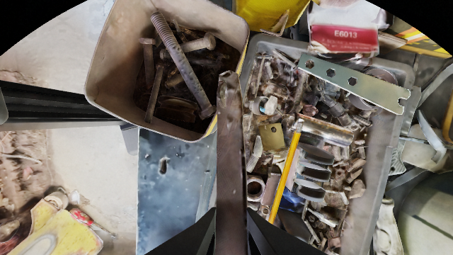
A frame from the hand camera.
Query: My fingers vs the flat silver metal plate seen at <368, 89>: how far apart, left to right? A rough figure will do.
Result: Best guess: 18 cm to the right.
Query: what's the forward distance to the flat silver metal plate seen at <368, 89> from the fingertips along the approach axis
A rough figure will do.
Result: About 12 cm.
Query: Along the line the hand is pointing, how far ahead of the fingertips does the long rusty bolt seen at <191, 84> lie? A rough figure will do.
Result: Looks like 11 cm.
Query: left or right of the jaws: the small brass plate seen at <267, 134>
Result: Right for the small brass plate seen at <267, 134>.
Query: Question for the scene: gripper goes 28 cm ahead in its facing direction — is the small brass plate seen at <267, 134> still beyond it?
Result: No
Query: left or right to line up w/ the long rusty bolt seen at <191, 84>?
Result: From what I can see, left.
